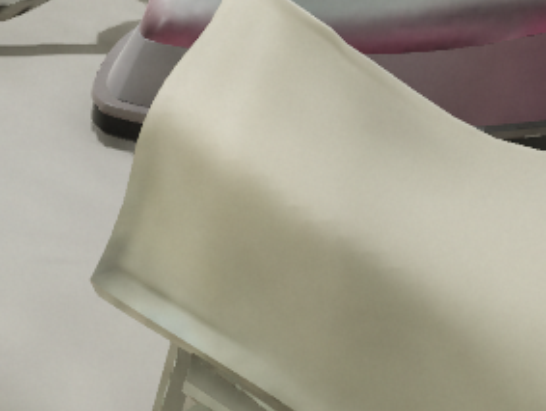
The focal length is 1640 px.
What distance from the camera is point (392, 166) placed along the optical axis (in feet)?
0.724

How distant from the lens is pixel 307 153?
8.11 inches

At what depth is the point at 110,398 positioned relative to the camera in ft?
0.683

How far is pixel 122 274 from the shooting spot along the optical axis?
13.8cm

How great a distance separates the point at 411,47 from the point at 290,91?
0.098 meters

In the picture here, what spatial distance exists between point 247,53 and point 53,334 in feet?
0.152

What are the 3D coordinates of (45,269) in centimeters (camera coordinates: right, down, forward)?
(-3.3, 0.9, 23.9)

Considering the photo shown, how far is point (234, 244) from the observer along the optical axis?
159 millimetres

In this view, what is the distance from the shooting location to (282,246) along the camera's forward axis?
0.168 m

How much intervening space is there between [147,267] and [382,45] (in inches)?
6.88

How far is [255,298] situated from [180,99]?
0.163 feet

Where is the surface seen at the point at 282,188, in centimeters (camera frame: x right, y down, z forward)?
(0.1, -0.2, 18.8)

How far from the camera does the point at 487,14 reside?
0.321 m

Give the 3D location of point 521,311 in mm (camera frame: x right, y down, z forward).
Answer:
(28, 12, 188)

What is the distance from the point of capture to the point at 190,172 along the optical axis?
17.1 centimetres

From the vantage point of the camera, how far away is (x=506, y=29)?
325 mm
